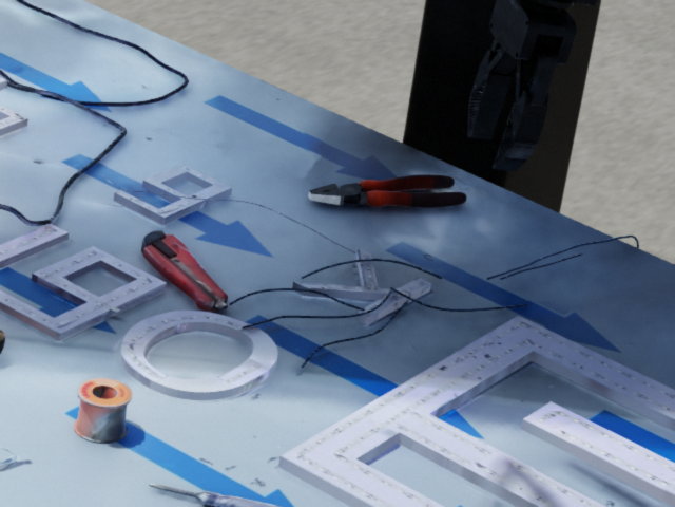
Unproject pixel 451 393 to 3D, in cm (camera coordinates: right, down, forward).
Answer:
(10.5, 12.8, 233.8)

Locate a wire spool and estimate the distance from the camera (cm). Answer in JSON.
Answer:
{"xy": [103, 409], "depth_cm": 219.1}

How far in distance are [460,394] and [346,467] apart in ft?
0.589

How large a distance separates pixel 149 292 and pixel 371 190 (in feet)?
1.135

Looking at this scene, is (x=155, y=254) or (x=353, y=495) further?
(x=155, y=254)

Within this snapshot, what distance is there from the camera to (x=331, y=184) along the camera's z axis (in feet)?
8.791

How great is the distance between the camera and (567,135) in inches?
124.09

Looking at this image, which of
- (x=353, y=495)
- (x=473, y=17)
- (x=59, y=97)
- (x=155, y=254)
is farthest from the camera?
(x=473, y=17)

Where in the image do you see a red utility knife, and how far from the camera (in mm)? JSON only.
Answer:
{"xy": [182, 265], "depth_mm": 2481}

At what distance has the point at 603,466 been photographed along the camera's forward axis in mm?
2275

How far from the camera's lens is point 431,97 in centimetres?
307.0

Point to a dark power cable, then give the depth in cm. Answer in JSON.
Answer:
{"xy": [73, 102], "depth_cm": 277.8}

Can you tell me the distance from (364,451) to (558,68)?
0.949 m

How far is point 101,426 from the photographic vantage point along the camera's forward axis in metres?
2.199

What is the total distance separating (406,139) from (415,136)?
15 millimetres

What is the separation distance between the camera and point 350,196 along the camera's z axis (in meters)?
2.663

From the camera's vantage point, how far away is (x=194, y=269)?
8.125 feet

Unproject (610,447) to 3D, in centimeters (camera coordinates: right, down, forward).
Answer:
(24.5, 17.4, 229.4)

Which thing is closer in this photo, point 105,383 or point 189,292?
point 105,383

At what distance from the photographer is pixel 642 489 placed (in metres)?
2.256
